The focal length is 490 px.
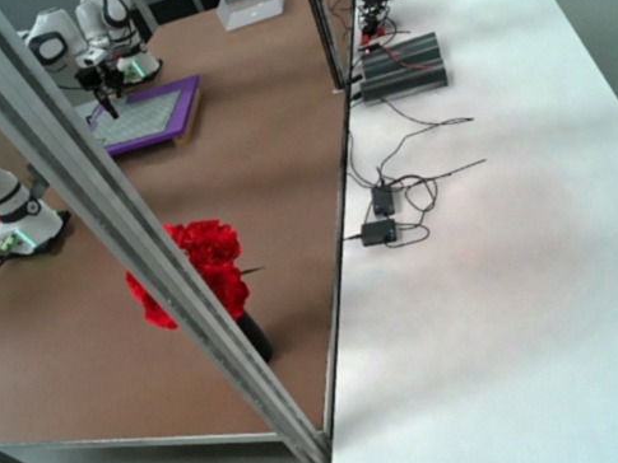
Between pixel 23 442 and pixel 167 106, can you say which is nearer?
pixel 23 442

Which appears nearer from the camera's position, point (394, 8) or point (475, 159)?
point (475, 159)

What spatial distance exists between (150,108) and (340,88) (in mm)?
760

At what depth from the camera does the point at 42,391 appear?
1.18 metres

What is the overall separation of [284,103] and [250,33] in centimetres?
76.4

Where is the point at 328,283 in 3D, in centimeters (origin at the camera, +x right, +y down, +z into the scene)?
(4.5, 12.1, 113.9)

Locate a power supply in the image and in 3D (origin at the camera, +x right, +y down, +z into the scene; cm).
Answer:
[432,80], at (38.8, -47.5, 152.9)

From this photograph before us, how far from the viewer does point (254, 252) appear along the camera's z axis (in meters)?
1.29

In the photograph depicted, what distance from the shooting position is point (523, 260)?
1026 millimetres

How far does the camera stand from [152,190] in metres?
1.65

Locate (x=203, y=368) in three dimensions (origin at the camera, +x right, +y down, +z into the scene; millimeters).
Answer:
(-236, 305, 1083)

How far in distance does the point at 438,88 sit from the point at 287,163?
0.54 meters

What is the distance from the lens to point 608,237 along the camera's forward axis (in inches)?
39.42

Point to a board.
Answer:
(179, 122)

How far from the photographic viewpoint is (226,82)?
6.714ft

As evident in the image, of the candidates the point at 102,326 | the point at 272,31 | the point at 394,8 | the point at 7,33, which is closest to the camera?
the point at 7,33

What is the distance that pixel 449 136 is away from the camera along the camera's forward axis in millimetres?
1369

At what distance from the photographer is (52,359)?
4.086 feet

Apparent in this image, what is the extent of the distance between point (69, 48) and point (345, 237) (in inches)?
41.43

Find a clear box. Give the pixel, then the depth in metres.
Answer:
[235,4], 2.557 metres
